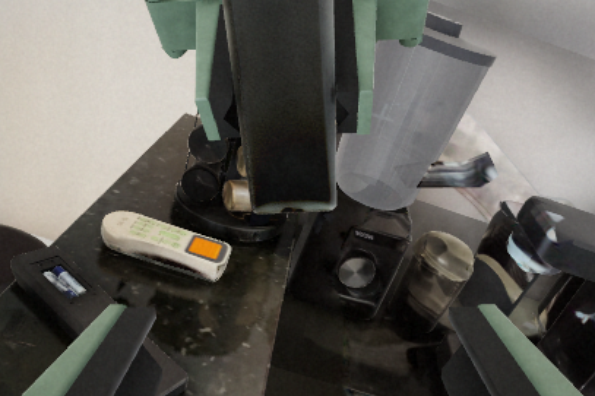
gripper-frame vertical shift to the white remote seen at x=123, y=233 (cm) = down 11.1
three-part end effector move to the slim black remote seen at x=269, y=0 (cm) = left 1.0; up 8.7; forward 3.6
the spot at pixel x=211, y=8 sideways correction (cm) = left 3.5
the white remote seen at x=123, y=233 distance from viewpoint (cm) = 54.6
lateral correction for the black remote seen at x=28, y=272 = left
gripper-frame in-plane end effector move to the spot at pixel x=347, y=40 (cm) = right 1.6; up 7.6
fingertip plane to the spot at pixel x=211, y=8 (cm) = 8.4
